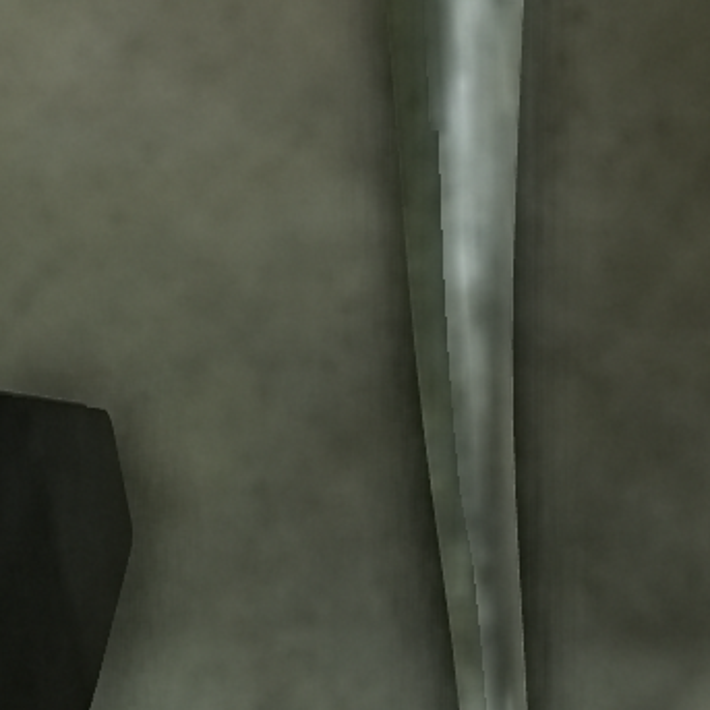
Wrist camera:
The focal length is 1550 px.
(1) Estimate the camera's range to the spot at x=630, y=185.
Solution: Its depth is about 128 mm.
(2) Give the 3D distance separating the spot at x=630, y=185 and the spot at x=485, y=164.
Solution: roughly 13 mm
(3) Compute the norm of the vector from the spot at x=158, y=622 to the spot at x=253, y=257.
Solution: ~31 mm
(4) The spot at x=253, y=257: less than 300 mm from camera?
Solution: Yes
(5) How far from the camera would you say the spot at x=535, y=36 is?
Solution: 131 mm from the camera.
